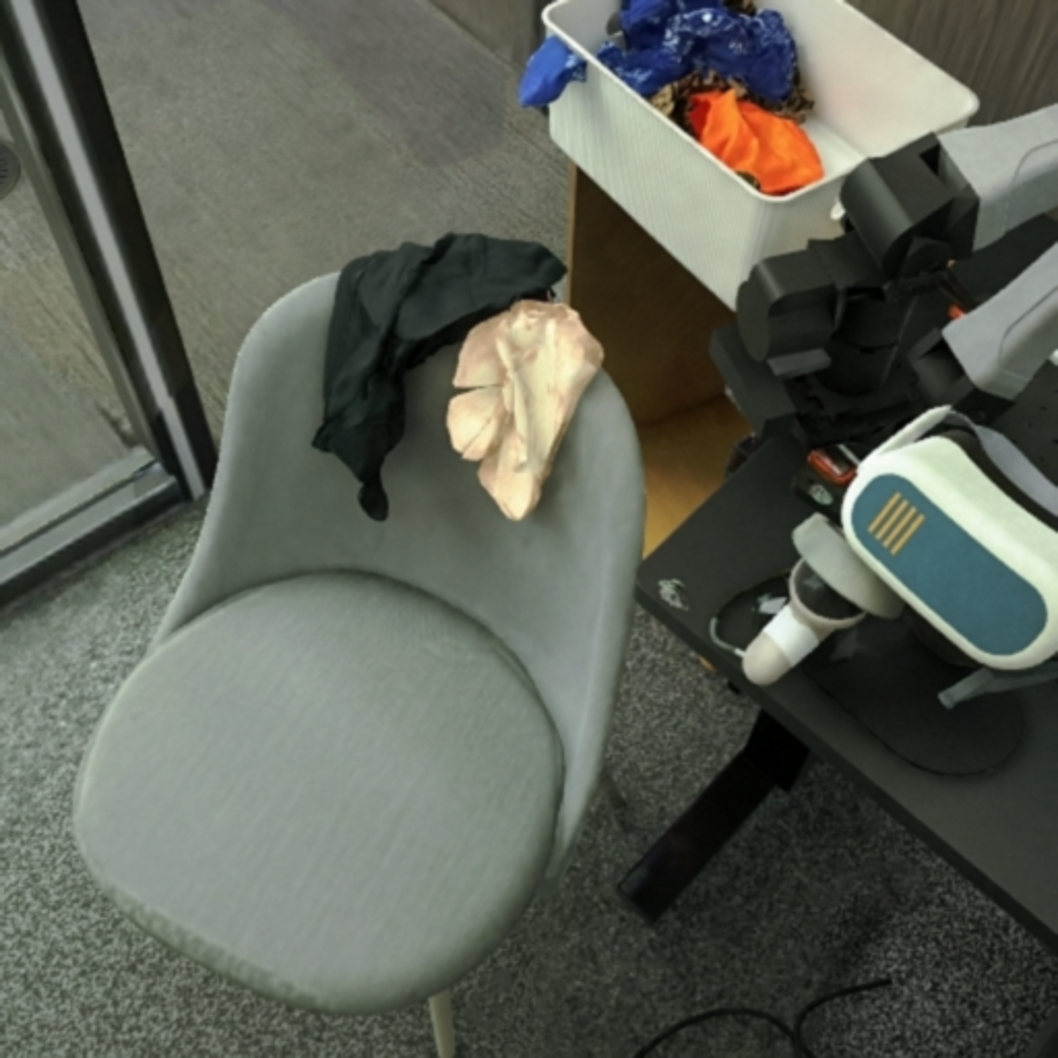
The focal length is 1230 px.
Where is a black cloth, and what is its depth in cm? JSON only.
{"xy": [399, 323], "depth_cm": 106.1}
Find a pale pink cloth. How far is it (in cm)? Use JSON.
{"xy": [556, 344], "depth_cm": 103.5}
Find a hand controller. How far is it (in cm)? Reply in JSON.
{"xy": [773, 654], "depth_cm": 87.0}
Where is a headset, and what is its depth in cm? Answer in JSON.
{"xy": [982, 507], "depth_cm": 74.2}
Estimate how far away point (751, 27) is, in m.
1.390
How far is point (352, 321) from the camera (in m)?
1.106
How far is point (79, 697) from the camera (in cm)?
177.5
